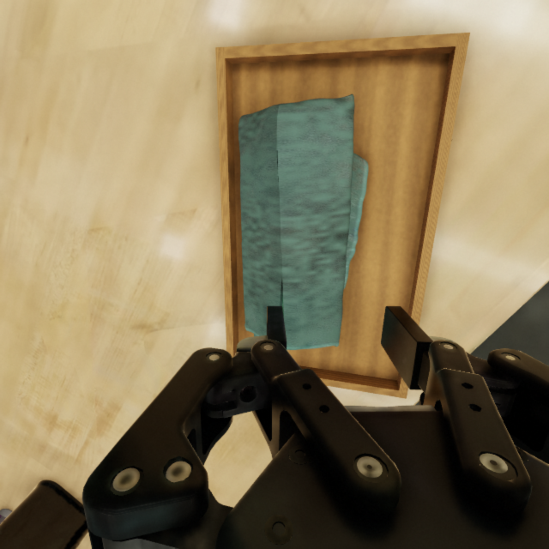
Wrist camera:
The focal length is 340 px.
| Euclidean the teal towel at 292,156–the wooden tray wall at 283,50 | 0.09 metres. |
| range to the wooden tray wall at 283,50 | 0.26 metres. |
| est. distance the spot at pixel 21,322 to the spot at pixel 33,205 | 0.18 metres. |
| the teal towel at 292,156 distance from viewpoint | 0.25 metres. |
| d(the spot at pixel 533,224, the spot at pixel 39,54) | 0.49 metres. |
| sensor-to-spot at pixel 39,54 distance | 0.34 metres. |
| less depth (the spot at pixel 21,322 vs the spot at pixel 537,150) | The spot at pixel 537,150. |
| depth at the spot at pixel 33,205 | 0.40 metres. |
